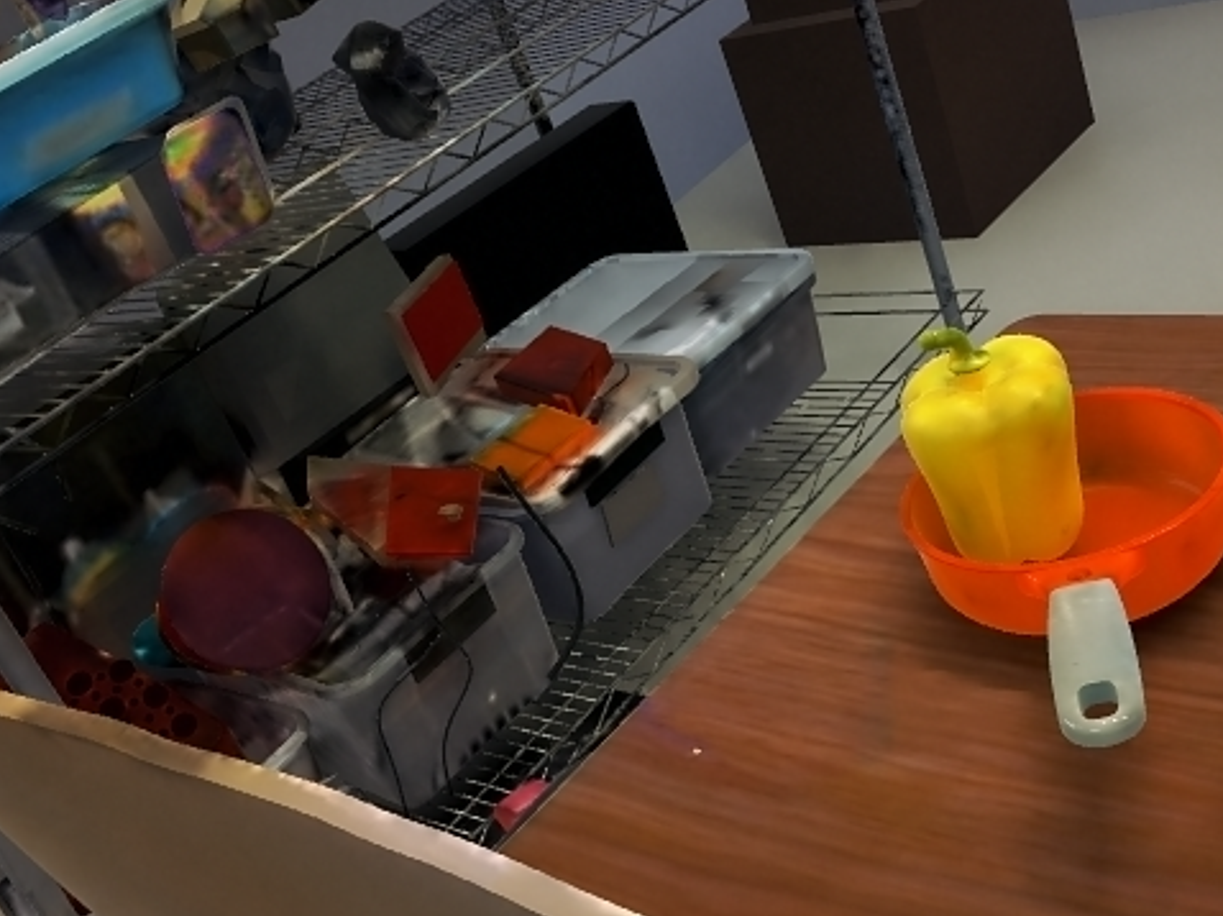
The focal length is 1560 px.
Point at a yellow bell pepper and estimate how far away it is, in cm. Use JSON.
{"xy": [996, 507], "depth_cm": 42.5}
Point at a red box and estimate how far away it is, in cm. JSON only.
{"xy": [571, 374], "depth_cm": 179.1}
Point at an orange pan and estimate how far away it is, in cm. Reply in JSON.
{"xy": [1188, 523], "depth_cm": 39.2}
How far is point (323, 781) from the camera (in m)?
1.532
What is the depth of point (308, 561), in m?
1.571
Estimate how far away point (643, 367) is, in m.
1.815
